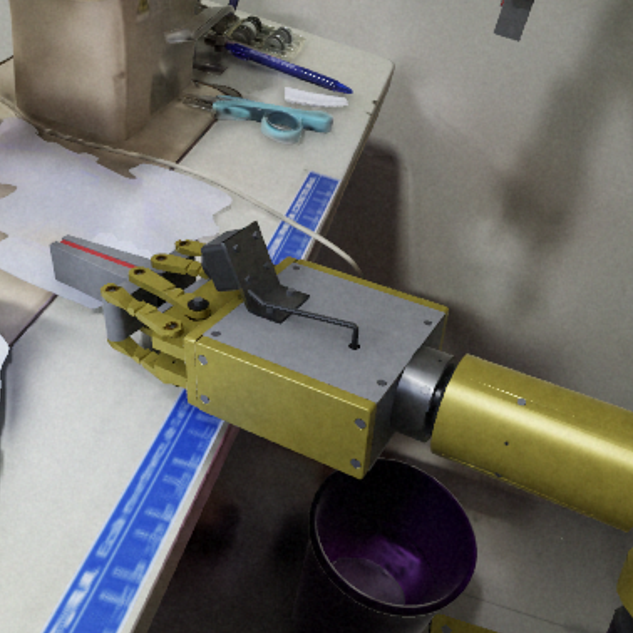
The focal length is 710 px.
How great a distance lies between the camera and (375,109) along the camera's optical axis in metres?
0.721

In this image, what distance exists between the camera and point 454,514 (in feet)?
3.396

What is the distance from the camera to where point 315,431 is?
308 mm

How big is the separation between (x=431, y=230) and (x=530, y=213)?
0.153 metres

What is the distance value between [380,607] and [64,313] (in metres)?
0.641

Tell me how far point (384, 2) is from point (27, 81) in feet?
1.793

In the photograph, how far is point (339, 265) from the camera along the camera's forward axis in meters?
1.198

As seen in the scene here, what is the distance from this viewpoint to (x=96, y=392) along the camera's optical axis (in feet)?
1.211

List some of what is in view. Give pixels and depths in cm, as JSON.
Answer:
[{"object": "light blue thread snips", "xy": [313, 118], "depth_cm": 64.0}, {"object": "purple bucket", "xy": [374, 511], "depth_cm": 113.0}]

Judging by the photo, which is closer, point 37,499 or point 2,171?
point 37,499

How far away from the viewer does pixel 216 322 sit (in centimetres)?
33.2

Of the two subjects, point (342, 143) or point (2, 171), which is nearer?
point (2, 171)

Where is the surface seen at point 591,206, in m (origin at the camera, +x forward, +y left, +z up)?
(1.030, -0.408, 0.163)

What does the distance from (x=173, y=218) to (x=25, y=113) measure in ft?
0.562

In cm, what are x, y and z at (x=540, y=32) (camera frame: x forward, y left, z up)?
(90.7, -29.1, 36.9)

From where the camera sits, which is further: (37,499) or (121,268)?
(121,268)

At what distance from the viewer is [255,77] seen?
711 mm

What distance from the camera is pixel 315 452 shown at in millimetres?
315
